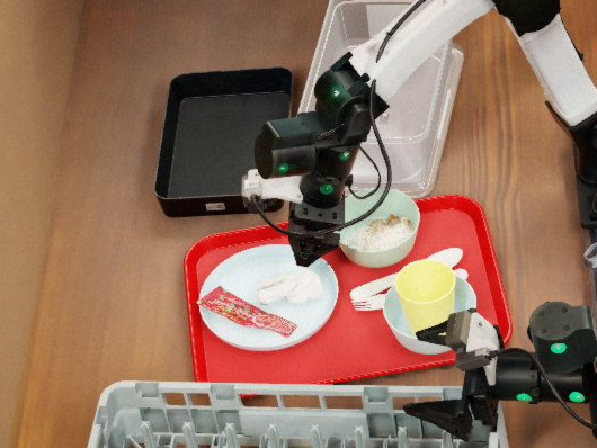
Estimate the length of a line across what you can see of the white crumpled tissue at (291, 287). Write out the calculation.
Actual span ≈ 8.5 cm
Edges: (256, 293), (320, 283)
Span in the image = √((320 - 256)² + (293 - 283)²) = 65 px
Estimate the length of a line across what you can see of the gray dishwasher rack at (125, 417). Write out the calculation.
Actual span ≈ 50.7 cm
Edges: (90, 435), (506, 435)
Span in the image = 506 - 90 = 416 px
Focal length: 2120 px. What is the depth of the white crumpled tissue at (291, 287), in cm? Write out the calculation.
Distance from the camera = focal length · actual span / span in the image = 2120 · 8.5 / 65 = 277.2 cm
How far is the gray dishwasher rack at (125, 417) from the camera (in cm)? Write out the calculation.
Distance from the camera = focal length · actual span / span in the image = 2120 · 50.7 / 416 = 258.4 cm
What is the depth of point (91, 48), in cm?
326.5
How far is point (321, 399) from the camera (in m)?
2.575
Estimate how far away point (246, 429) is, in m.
2.632
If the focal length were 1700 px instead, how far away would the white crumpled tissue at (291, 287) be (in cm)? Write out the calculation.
Distance from the camera = focal length · actual span / span in the image = 1700 · 8.5 / 65 = 222.3 cm
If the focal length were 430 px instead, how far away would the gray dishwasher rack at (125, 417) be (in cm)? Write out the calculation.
Distance from the camera = focal length · actual span / span in the image = 430 · 50.7 / 416 = 52.4 cm
